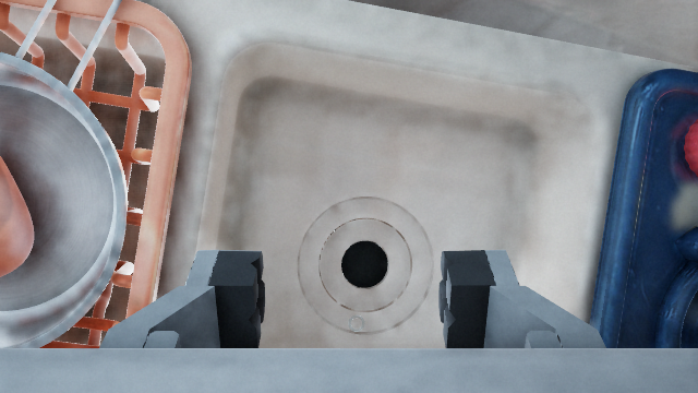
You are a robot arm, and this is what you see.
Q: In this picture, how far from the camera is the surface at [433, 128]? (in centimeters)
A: The camera sees the surface at [433, 128] at a depth of 30.5 cm.
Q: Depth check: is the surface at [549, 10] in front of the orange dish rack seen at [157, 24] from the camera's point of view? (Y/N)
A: N
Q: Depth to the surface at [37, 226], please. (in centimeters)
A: The surface at [37, 226] has a depth from the camera of 25.4 cm.
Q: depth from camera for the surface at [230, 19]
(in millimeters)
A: The depth of the surface at [230, 19] is 240 mm.
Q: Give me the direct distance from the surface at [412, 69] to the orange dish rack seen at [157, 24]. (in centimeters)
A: The straight-line distance between the surface at [412, 69] and the orange dish rack seen at [157, 24] is 8.5 cm.
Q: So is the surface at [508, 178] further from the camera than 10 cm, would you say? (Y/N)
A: Y
